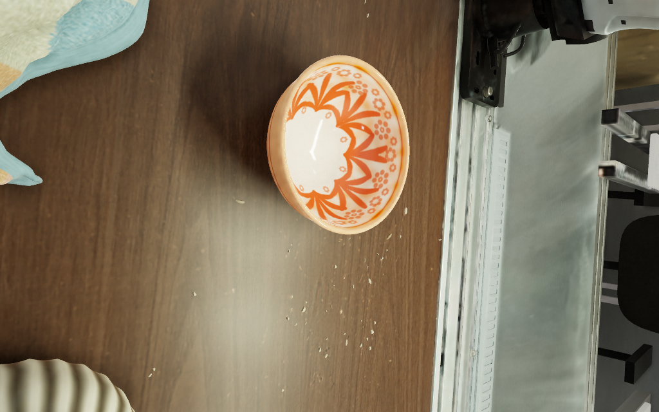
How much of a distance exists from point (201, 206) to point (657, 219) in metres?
1.83

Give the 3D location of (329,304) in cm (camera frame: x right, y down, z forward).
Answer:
(0.0, 8.2, 32.6)

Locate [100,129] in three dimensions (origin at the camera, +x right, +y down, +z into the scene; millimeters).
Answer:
(-124, -42, 213)

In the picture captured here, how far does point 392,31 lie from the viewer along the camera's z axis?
14.31 inches

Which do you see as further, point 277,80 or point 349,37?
point 349,37

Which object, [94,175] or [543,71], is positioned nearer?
[94,175]

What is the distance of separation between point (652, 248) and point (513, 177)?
140.7cm

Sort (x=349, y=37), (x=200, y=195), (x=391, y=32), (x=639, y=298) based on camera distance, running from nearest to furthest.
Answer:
(x=200, y=195) → (x=349, y=37) → (x=391, y=32) → (x=639, y=298)

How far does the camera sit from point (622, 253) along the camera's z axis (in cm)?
156.6

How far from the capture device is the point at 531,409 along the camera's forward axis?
1.975 feet

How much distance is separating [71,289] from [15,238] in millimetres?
37

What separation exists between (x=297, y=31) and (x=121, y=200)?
175mm

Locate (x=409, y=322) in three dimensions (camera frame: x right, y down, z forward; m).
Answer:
(0.081, 0.118, 0.398)

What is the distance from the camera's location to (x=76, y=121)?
205 mm

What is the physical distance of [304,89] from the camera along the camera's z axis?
26.4cm

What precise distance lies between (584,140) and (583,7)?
0.45 metres

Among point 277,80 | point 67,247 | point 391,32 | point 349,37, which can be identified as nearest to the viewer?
point 67,247

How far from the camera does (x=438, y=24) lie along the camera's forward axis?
1.344 ft

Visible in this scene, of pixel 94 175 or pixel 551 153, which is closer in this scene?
pixel 94 175

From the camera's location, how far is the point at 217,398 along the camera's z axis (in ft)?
0.87

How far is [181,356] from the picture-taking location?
0.25 m

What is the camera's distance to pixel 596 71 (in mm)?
737

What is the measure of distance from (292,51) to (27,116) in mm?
172
